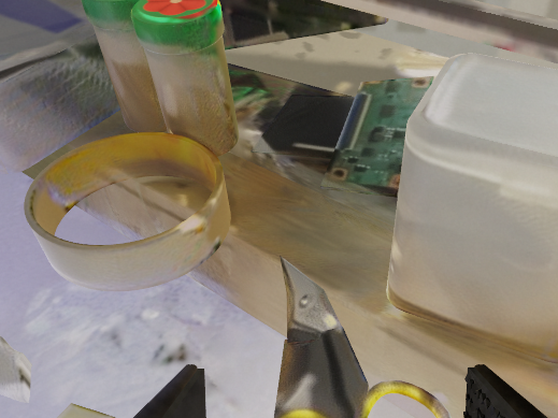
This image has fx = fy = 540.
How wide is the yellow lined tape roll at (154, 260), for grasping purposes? Approx. 7.8 centimeters.
